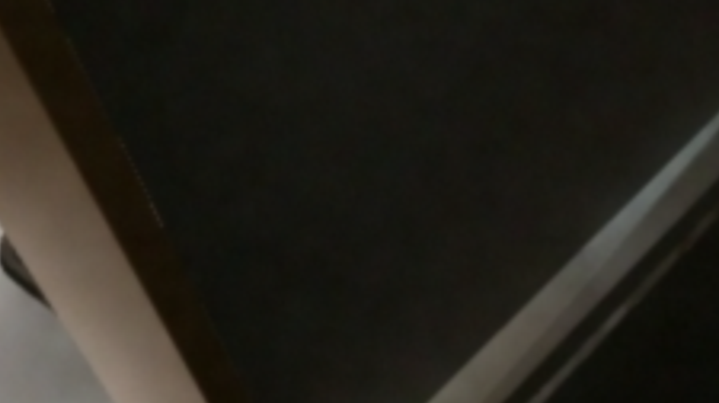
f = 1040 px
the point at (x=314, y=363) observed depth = 30 cm
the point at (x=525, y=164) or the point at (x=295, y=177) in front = the point at (x=295, y=177)
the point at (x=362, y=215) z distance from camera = 29 cm
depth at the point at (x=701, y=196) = 39 cm
